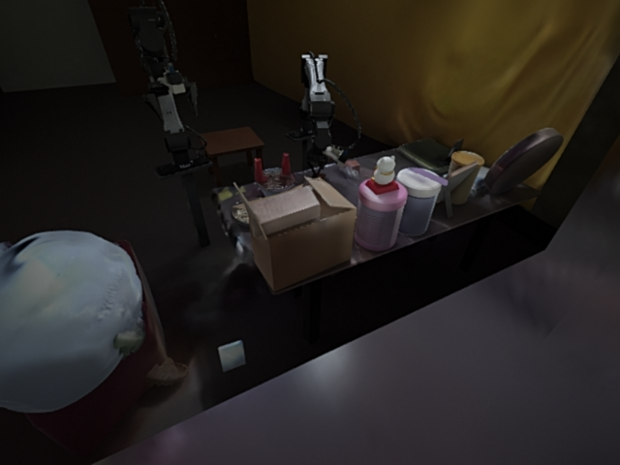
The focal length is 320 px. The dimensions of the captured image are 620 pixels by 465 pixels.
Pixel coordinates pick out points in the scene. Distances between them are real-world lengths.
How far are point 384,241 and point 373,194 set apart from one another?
15.0cm

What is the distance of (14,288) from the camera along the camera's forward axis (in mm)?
649

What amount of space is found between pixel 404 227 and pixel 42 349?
0.910 m

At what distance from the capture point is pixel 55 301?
25.70 inches

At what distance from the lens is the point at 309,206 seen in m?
0.751

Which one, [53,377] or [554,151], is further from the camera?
[554,151]

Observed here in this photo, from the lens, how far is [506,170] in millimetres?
1039

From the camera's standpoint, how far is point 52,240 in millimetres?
750

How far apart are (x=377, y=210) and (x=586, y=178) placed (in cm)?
110.8

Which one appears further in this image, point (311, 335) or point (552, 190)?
point (552, 190)

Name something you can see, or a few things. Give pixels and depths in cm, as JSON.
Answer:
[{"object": "pink jar", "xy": [382, 232], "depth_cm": 90.7}, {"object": "round wall clock", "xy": [531, 147], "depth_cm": 98.3}, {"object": "dark green rectangular slab", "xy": [420, 156], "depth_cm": 137.2}]

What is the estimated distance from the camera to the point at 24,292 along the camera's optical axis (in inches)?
25.38

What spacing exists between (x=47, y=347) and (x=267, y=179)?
757 mm

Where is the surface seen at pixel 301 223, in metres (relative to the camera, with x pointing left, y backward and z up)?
(0.016, -0.780, 0.023)

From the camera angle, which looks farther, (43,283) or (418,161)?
(418,161)

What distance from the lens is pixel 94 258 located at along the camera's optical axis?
29.19 inches

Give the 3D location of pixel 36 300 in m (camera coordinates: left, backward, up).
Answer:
(0.513, -0.633, -0.128)
